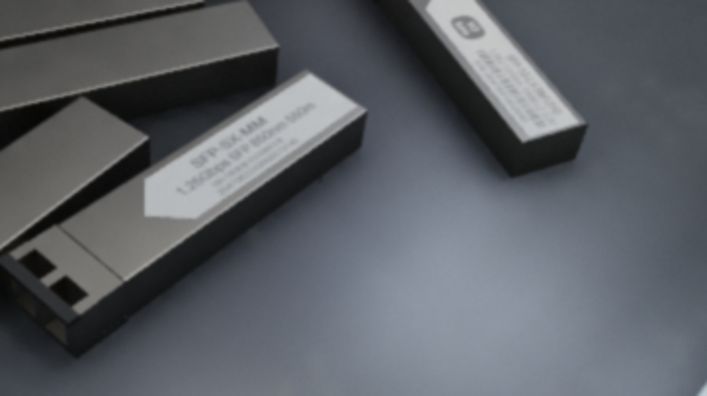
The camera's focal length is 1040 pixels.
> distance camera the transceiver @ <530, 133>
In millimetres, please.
163 mm
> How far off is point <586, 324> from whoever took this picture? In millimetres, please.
150 mm
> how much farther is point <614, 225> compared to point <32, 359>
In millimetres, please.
28 mm
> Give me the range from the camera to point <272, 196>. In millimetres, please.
153 mm
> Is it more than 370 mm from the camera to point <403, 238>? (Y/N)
N
